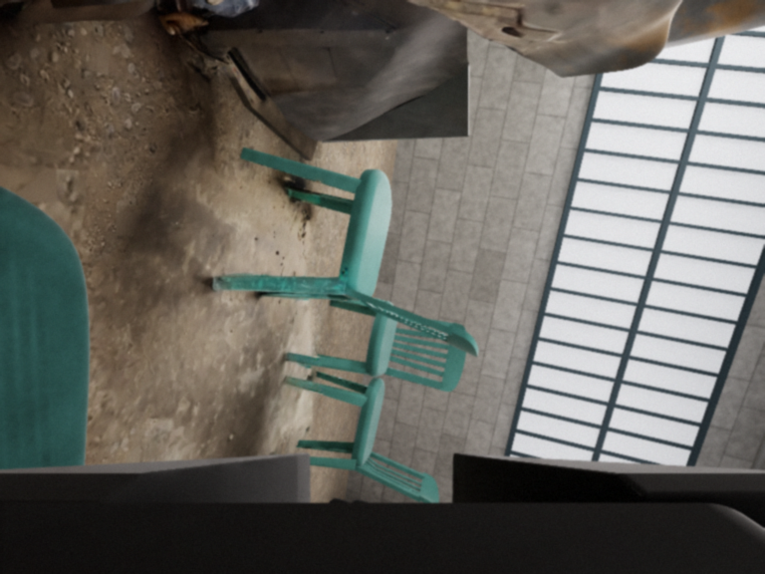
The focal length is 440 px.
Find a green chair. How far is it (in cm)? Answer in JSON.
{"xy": [367, 264], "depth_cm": 134.4}
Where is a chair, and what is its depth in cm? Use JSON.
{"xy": [380, 339], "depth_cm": 189.7}
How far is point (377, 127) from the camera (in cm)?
169.2
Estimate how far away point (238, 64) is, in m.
1.13
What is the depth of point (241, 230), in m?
1.40
